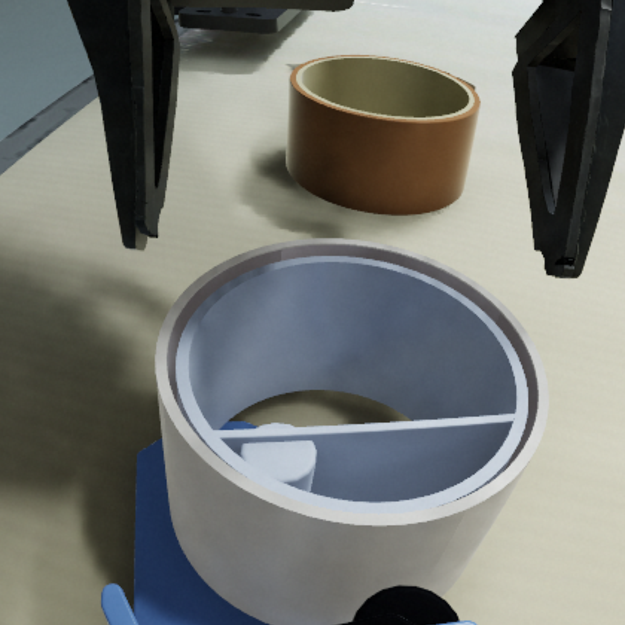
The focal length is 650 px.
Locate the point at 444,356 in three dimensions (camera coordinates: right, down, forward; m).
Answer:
(0.033, 0.011, 0.161)

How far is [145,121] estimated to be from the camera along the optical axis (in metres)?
0.121

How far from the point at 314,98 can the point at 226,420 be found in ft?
0.480

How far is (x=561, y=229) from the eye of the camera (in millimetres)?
137

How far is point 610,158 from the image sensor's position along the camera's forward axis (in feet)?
0.418

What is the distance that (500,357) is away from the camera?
14.0cm

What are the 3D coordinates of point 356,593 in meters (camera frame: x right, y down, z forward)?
(0.010, 0.053, 0.115)

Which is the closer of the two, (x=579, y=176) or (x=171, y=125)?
(x=579, y=176)

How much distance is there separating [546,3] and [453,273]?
7.8cm

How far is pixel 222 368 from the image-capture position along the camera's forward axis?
0.517 feet

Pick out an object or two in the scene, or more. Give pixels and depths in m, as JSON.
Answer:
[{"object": "brown tape roll", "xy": [384, 127], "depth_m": 0.247}]

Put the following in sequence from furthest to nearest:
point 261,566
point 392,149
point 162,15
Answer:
1. point 392,149
2. point 162,15
3. point 261,566

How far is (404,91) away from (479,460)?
9.19 inches

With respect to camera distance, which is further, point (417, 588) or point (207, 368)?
point (207, 368)

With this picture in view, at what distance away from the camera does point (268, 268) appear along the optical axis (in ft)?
0.501

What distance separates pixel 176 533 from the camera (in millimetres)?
143

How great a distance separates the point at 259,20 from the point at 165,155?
285 millimetres

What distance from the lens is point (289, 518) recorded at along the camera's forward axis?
0.101 metres
